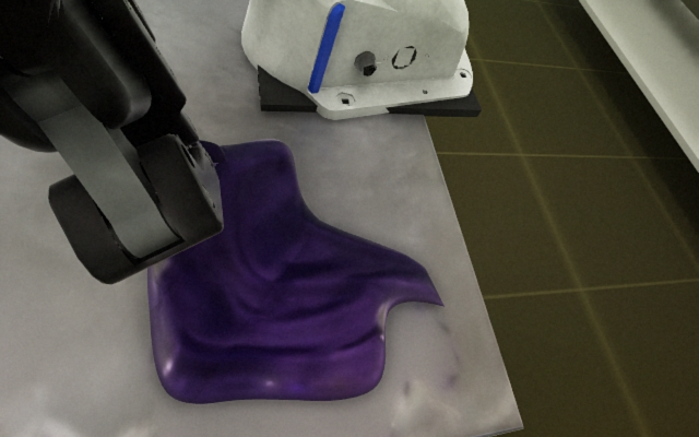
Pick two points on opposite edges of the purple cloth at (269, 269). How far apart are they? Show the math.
Real size ≈ 16.6 cm
Endpoints: (147, 273), (422, 266)
Size in pixels = √((422 - 147)² + (273 - 266)²) = 275 px
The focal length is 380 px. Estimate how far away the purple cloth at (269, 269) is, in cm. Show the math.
Distance from the camera = focal length × real size / size in pixels = 380 × 16.6 / 275 = 22.9 cm
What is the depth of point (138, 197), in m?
0.075
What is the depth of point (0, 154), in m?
0.245
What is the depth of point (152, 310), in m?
0.196
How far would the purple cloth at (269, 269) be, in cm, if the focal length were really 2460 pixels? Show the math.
Distance from the camera = focal length × real size / size in pixels = 2460 × 16.6 / 275 = 148.5 cm
